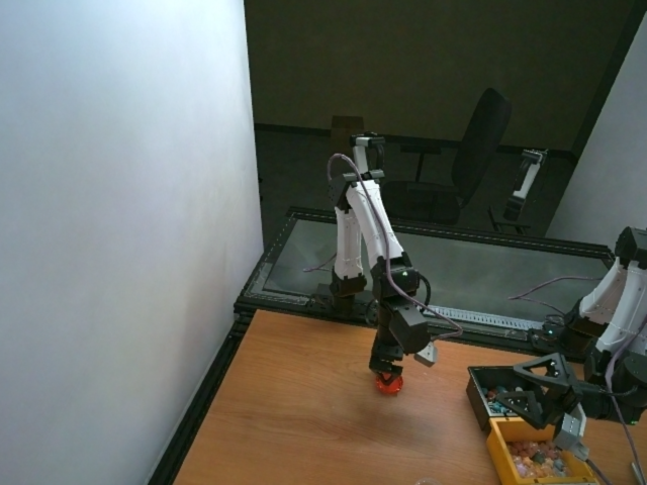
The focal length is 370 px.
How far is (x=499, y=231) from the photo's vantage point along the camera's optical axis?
1.446m

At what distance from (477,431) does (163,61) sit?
3.113ft

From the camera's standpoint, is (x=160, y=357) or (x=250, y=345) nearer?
(x=160, y=357)

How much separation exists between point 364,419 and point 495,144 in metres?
1.534

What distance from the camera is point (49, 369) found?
1.556 ft

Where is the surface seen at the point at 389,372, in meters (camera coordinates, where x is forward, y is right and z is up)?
(0.752, 0.136, -0.266)

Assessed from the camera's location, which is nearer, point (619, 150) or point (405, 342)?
point (405, 342)

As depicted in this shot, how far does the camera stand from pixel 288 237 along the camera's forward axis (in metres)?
1.380

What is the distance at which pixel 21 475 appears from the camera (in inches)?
17.93

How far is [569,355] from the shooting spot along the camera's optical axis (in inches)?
37.28

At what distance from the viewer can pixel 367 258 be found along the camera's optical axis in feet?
4.236

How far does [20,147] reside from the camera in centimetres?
39.9

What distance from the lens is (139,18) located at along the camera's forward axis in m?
0.548

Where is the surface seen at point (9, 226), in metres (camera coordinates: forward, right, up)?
(0.399, -0.341, 0.017)

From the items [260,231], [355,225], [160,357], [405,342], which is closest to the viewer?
[405,342]

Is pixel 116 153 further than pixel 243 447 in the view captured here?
No

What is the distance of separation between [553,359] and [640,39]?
4.699ft

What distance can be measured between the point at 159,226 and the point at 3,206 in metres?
0.282

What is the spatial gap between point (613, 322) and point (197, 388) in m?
0.916

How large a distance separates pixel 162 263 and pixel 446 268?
92.0cm

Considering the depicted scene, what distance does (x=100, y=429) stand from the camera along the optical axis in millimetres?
587

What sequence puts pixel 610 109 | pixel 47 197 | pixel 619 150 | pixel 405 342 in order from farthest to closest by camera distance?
pixel 610 109
pixel 619 150
pixel 405 342
pixel 47 197

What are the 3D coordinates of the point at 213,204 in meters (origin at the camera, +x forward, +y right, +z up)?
(0.872, -0.261, 0.090)
